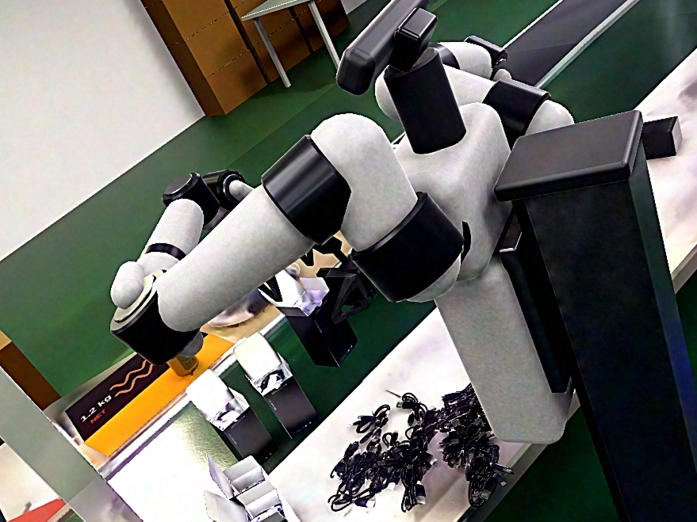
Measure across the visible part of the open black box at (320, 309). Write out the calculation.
Physical size ≈ 8.8 cm
Opposite edges: (294, 330), (335, 299)
Apparent size = √((335 − 294)² + (330 − 299)²) = 51 px
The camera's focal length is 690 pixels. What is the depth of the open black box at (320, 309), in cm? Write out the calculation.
Depth = focal length × physical size ÷ apparent size = 690 × 8.8 ÷ 51 = 119.1 cm
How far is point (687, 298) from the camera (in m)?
2.172
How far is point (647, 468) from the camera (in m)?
0.876
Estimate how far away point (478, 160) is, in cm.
72.1
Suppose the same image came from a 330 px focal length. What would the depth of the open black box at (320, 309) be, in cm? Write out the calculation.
Depth = focal length × physical size ÷ apparent size = 330 × 8.8 ÷ 51 = 56.9 cm
